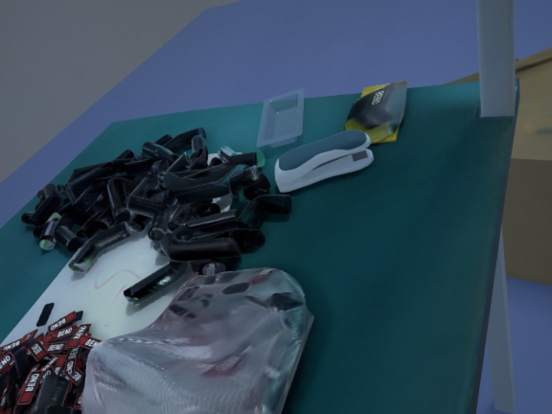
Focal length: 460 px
What's the as-the-crow-flies distance from the spot at 494,156 to the black bent tube near 81,257? (in m)

0.505 m

depth check: the spot at 85,275 vs the spot at 220,379, which is farther

the spot at 85,275

Along the viewing direction, how far away is the red black label near 63,331? (in m)

0.513 m

